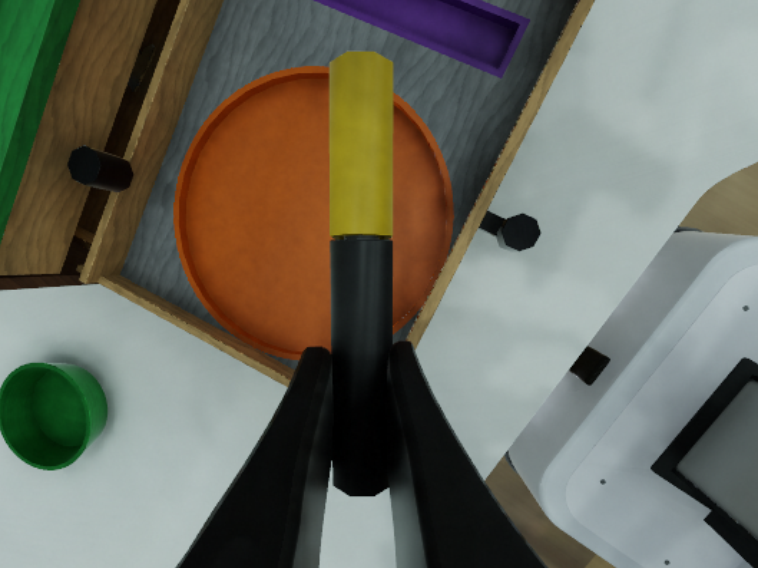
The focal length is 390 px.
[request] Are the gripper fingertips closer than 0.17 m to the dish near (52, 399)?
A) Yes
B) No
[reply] B
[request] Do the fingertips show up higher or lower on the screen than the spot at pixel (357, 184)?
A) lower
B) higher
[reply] A
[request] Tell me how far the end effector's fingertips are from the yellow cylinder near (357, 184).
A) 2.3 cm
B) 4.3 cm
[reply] B
